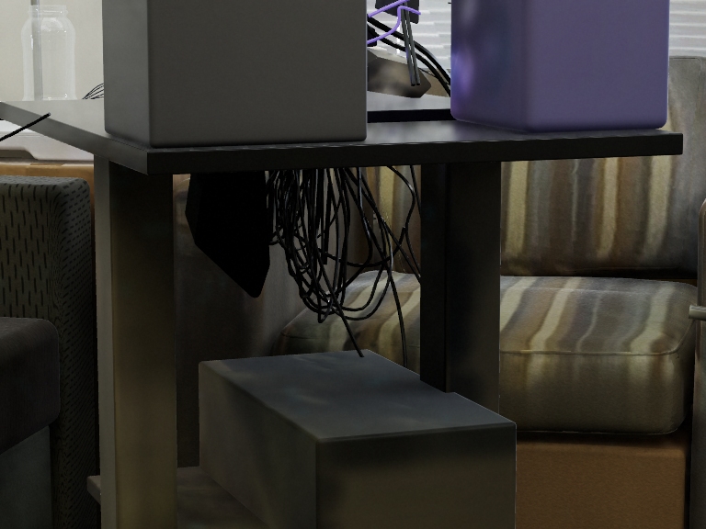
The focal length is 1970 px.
Operator: Which is nearer to us in this shot, the clear glass jar located at (44, 82) or pixel (104, 464)?
Robot: pixel (104, 464)
Operator: Please report the distance between the lens and pixel (181, 82). Answer in meters. Leave out the unit.
Robot: 1.80
Operator: how far is it the clear glass jar located at (44, 82) to pixel (212, 131)
Answer in meters. Leave out the unit.
Robot: 1.31
Operator: Give me the depth of pixel (142, 275). Answer in meters. Leave out the unit.
Robot: 2.13
Operator: Depth order question: does pixel (161, 519) come after pixel (212, 131) going away from the camera?
Robot: Yep
Operator: Tell me the distance from the camera to pixel (619, 39). Answer in meters. Leave out the unit.
Robot: 1.98
